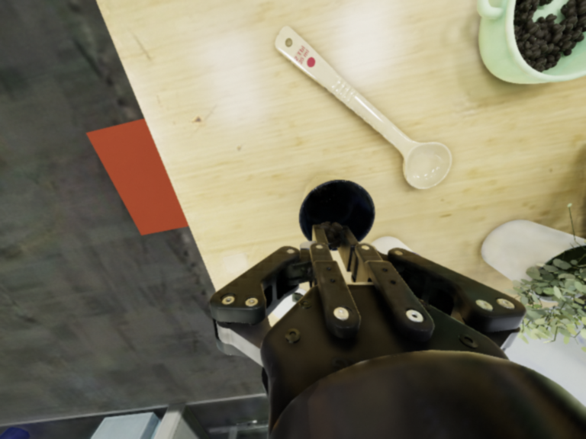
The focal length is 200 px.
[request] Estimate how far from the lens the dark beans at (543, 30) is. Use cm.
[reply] 23.8
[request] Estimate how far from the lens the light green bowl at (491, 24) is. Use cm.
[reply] 22.3
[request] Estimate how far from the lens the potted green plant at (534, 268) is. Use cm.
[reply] 26.5
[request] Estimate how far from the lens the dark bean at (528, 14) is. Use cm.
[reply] 22.7
